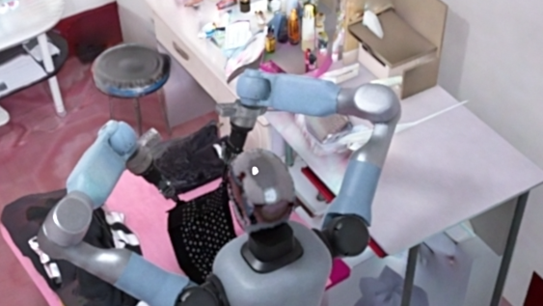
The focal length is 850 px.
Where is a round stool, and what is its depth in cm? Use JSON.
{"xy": [110, 72], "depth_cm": 349.7}
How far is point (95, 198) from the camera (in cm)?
199.7
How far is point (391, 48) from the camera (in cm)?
267.9
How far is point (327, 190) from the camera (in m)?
2.58
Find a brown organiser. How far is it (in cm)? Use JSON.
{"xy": [402, 31], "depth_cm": 274.1}
